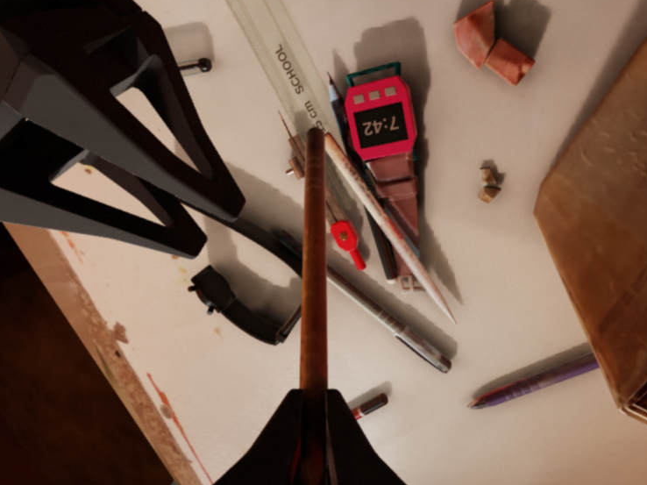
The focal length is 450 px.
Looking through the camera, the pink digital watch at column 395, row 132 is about 10.0 inches away.
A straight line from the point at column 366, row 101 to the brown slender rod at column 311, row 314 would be 6.5 inches long.
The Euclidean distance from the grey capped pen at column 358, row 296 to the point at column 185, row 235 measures 5.9 inches.
